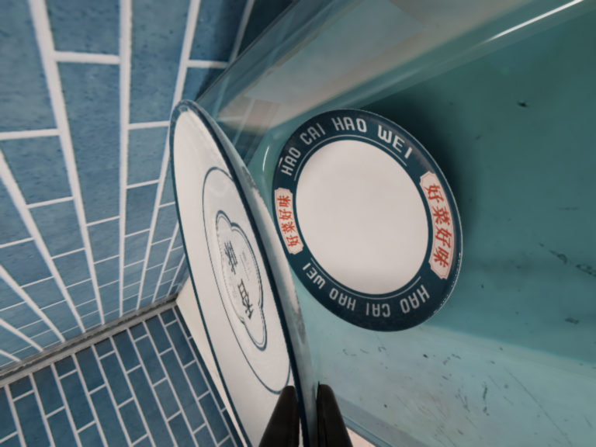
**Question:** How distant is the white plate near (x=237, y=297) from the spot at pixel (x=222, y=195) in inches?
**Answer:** 2.4 inches

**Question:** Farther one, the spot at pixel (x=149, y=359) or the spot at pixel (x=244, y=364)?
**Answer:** the spot at pixel (x=149, y=359)

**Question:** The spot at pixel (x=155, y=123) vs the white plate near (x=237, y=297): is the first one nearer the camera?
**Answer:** no

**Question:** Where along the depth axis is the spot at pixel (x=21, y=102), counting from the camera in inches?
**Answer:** 7.2 inches

